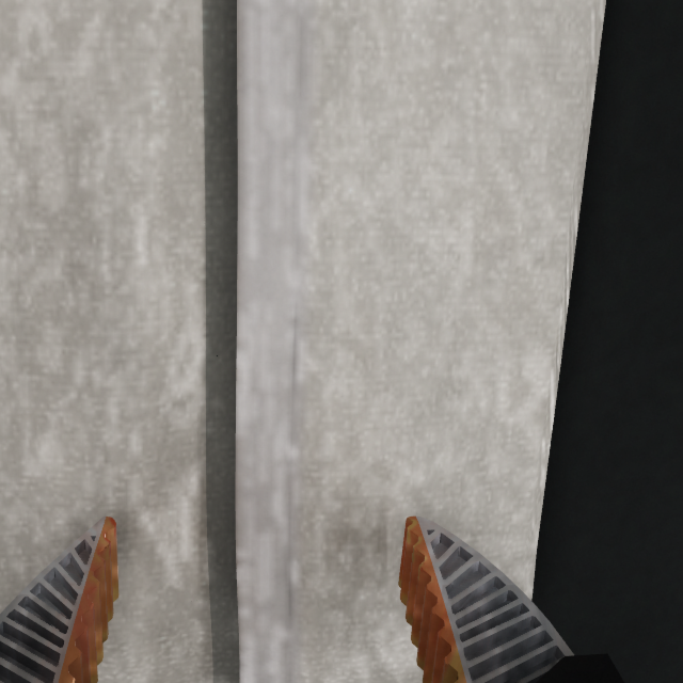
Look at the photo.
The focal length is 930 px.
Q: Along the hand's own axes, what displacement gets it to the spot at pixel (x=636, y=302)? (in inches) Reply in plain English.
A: 2.9 in right, 1.4 in up and 1.5 in forward in the gripper frame.
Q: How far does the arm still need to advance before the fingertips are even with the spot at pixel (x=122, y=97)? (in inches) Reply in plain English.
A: Estimated 0.7 in.
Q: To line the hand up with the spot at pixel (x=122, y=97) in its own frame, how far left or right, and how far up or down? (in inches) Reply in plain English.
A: The alignment correction needed for the spot at pixel (x=122, y=97) in the tool frame is 0.8 in left and 3.0 in up.
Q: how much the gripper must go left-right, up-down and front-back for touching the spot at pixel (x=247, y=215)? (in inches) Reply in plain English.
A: Shift 0.1 in left, 2.4 in up and 0.5 in forward.
